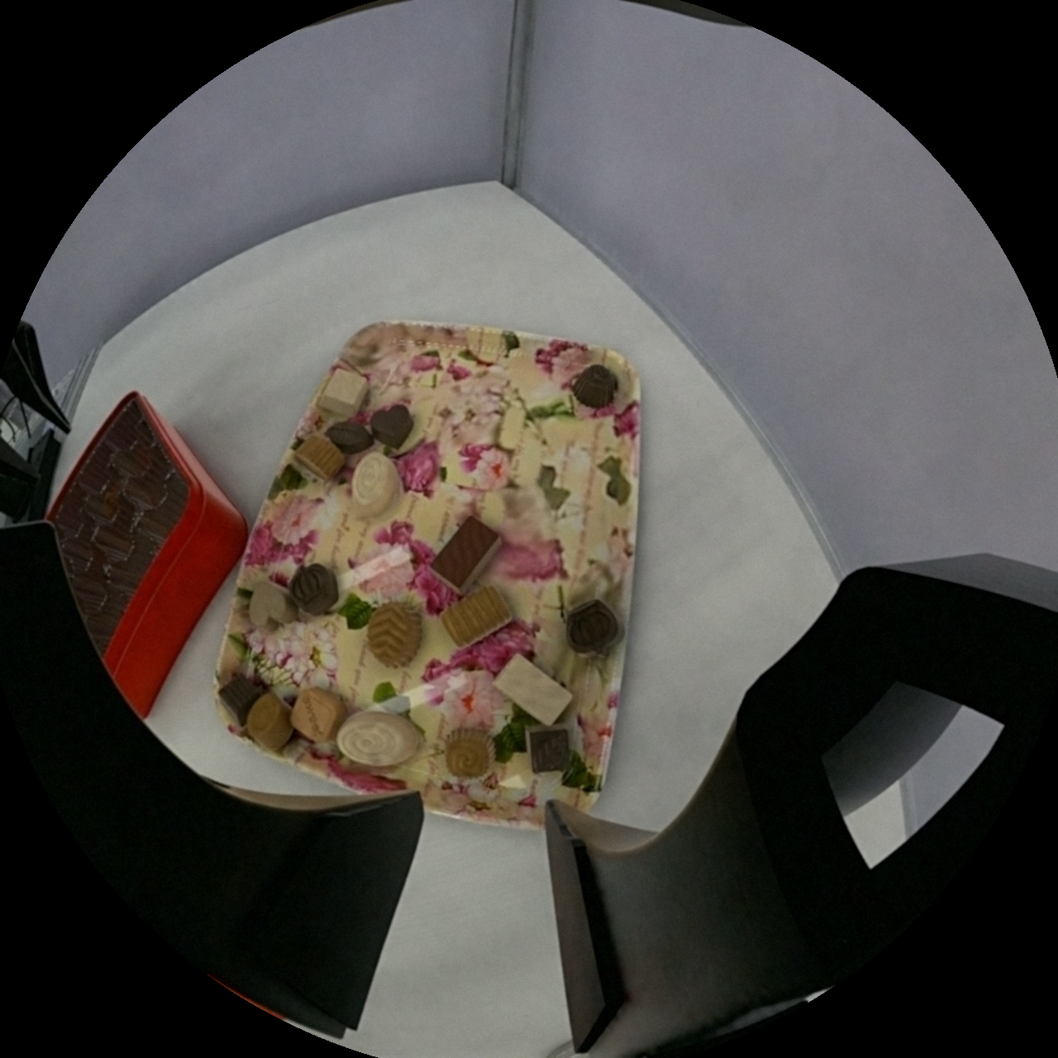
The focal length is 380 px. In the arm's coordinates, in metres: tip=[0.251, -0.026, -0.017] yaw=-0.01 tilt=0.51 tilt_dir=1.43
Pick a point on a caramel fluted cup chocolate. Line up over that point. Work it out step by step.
Caramel fluted cup chocolate: at (476, 744)
Spot straight below the gripper: (490, 742)
Offset right in the picture ≈ -0.006 m
Offset up in the picture ≈ 0.001 m
Picture right, in the arm's axes = (cos(yaw), sin(yaw)) = (cos(-0.01), sin(-0.01)) = (1.000, -0.010)
Picture up, in the arm's axes = (-sin(yaw), cos(yaw)) = (0.010, 1.000)
Move = offset right × picture right + offset up × picture up = -0.006 × (1.000, -0.010) + 0.001 × (0.010, 1.000) = (-0.006, 0.001) m
Target = tip + move = (0.251, -0.026) + (-0.006, 0.001) = (0.245, -0.025) m
Distance to move = √((-0.006)² + 0.001²) = 0.006 m
Lined up already (within 0.02 m)? 0.006 < 0.02, so yes
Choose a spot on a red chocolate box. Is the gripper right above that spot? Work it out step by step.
Red chocolate box: at (216, 554)
Spot straight below the gripper: (490, 742)
Offset right in the picture ≈ -0.166 m
Offset up in the picture ≈ 0.085 m
Picture right, in the arm's axes = (cos(yaw), sin(yaw)) = (cos(-0.01), sin(-0.01)) = (1.000, -0.010)
Picture up, in the arm's axes = (-sin(yaw), cos(yaw)) = (0.010, 1.000)
Move = offset right × picture right + offset up × picture up = -0.166 × (1.000, -0.010) + 0.085 × (0.010, 1.000) = (-0.165, 0.087) m
Target = tip + move = (0.251, -0.026) + (-0.165, 0.087) = (0.086, 0.061) m
Distance to move = √((-0.165)² + 0.087²) = 0.187 m
Lined up (within 0.02 m)? 0.187 ≥ 0.02, so no
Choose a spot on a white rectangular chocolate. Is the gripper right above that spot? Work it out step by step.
White rectangular chocolate: at (531, 685)
Spot straight below the gripper: (490, 742)
Offset right in the picture ≈ 0.020 m
Offset up in the picture ≈ 0.029 m
Picture right, in the arm's axes = (cos(yaw), sin(yaw)) = (cos(-0.01), sin(-0.01)) = (1.000, -0.010)
Picture up, in the arm's axes = (-sin(yaw), cos(yaw)) = (0.010, 1.000)
Move = offset right × picture right + offset up × picture up = 0.020 × (1.000, -0.010) + 0.029 × (0.010, 1.000) = (0.020, 0.029) m
Target = tip + move = (0.251, -0.026) + (0.020, 0.029) = (0.271, 0.003) m
Distance to move = √(0.020² + 0.029²) = 0.035 m
Lined up (within 0.02 m)? 0.035 ≥ 0.02, so no
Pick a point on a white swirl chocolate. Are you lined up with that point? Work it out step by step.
White swirl chocolate: at (395, 733)
Spot straight below the gripper: (490, 742)
Offset right in the picture ≈ -0.044 m
Offset up in the picture ≈ 0.003 m
Picture right, in the arm's axes = (cos(yaw), sin(yaw)) = (cos(-0.01), sin(-0.01)) = (1.000, -0.010)
Picture up, in the arm's axes = (-sin(yaw), cos(yaw)) = (0.010, 1.000)
Move = offset right × picture right + offset up × picture up = -0.044 × (1.000, -0.010) + 0.003 × (0.010, 1.000) = (-0.044, 0.003) m
Target = tip + move = (0.251, -0.026) + (-0.044, 0.003) = (0.207, -0.023) m
Distance to move = √((-0.044)² + 0.003²) = 0.044 m
Lined up (within 0.02 m)? 0.044 ≥ 0.02, so no
